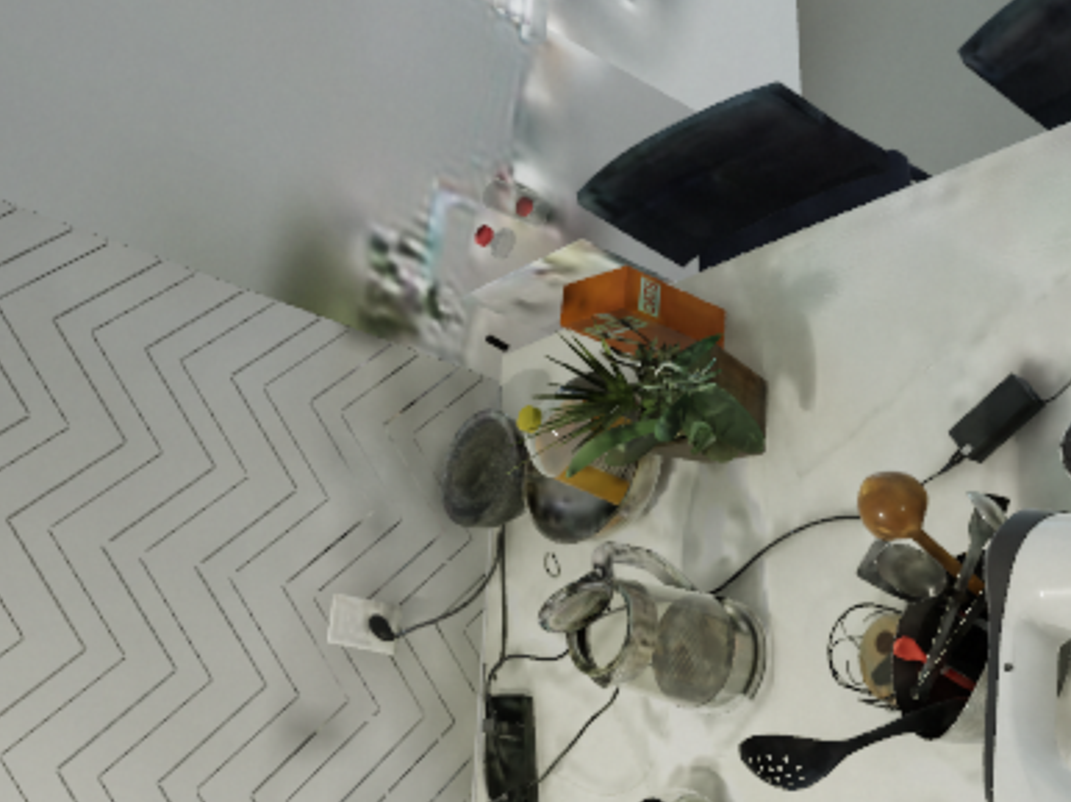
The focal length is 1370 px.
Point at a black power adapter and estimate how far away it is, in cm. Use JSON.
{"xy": [1000, 428], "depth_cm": 164.7}
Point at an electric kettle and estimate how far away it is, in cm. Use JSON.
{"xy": [672, 617], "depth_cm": 176.0}
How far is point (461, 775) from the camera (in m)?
2.203
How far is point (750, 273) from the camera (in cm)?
211.1
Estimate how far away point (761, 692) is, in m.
1.829
